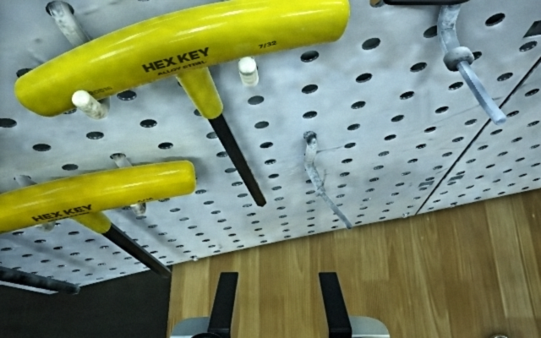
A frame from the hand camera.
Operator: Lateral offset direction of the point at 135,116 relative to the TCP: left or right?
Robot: left
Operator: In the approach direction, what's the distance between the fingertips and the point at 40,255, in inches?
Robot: 6.5 in
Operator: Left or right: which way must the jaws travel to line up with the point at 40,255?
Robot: left
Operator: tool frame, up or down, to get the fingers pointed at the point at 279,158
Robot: up
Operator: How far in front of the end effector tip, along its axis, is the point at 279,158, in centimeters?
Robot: 10.8 cm
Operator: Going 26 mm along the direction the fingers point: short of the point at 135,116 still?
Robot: yes
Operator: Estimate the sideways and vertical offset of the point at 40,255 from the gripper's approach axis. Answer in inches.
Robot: 7.4 in to the left; 2.6 in down
